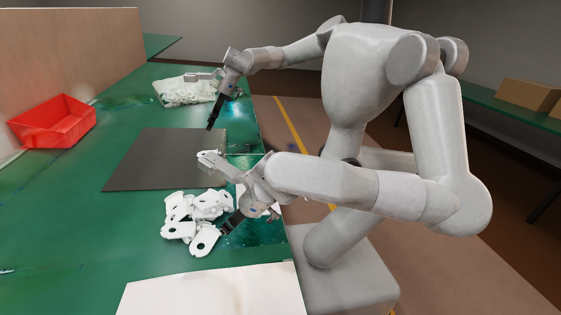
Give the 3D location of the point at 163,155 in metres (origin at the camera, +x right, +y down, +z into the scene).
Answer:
(-0.467, -0.008, 0.971)

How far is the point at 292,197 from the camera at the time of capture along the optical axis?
402 millimetres

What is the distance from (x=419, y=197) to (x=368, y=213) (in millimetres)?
618

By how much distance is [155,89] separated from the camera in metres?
1.46

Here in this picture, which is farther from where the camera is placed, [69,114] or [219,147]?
[69,114]

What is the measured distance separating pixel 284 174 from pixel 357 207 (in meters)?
0.15

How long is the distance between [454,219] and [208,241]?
544 mm

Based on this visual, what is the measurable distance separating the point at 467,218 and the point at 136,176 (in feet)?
3.03

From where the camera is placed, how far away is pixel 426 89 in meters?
0.47

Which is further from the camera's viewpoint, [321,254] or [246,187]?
[321,254]

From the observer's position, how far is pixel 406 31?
0.54 m

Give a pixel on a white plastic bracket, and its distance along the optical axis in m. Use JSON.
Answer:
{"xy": [211, 207], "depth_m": 0.677}

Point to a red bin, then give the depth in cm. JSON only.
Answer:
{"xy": [62, 130], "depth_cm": 104.5}

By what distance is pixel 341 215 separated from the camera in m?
1.04

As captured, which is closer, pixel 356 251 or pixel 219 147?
pixel 219 147

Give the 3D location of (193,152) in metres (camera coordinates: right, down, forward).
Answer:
(-0.361, -0.019, 1.013)

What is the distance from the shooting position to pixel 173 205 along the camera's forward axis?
0.72 metres

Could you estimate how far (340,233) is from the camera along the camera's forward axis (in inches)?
40.19

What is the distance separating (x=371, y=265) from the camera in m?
1.18
